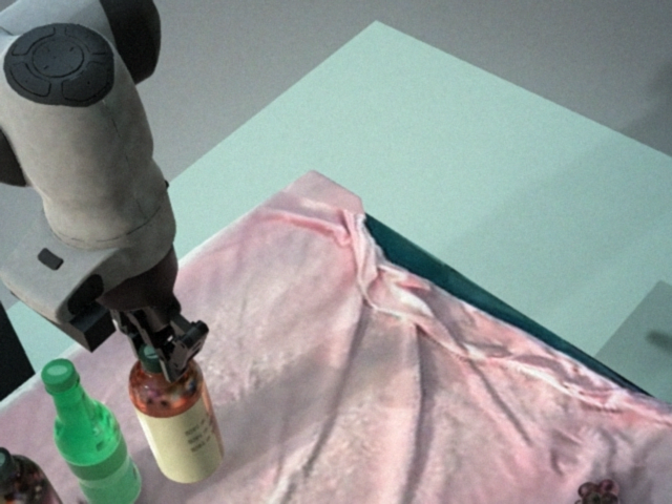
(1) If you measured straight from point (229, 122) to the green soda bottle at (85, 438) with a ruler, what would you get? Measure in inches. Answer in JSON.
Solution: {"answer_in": 65.7}
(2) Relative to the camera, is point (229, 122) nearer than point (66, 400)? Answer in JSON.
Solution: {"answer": false}
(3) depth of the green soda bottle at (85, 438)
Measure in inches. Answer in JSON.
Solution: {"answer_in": 41.7}
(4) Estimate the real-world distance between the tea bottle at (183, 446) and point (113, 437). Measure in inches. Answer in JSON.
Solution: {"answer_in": 3.9}
